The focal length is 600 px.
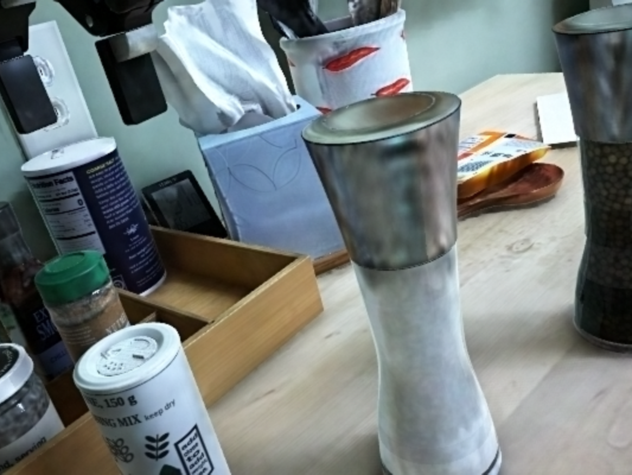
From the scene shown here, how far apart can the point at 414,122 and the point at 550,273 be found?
0.285m

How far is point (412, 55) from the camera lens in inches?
35.48

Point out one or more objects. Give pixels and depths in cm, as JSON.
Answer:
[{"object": "white shaker container", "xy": [173, 437], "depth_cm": 27.3}, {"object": "pepper grinder", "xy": [612, 261], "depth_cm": 34.9}, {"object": "salt grinder", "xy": [413, 409], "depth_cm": 28.3}]

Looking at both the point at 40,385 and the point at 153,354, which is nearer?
the point at 153,354

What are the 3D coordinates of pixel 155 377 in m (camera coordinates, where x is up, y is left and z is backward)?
(-0.061, 0.070, -0.261)

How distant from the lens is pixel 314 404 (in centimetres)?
38.3

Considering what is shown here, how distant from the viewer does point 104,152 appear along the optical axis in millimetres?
508

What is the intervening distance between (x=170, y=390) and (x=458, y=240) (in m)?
0.337

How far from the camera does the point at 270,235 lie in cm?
54.5

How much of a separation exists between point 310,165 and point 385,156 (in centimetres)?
31.4

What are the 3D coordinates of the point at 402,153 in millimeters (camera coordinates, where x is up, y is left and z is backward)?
(30, -32, -220)

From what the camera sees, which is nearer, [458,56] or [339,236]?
[339,236]

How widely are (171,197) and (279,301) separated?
0.248 metres

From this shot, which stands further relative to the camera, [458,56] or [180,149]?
[458,56]

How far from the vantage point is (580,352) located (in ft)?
1.226

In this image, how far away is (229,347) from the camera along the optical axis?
0.408 meters

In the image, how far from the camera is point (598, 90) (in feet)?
1.006

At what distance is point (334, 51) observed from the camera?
25.22 inches
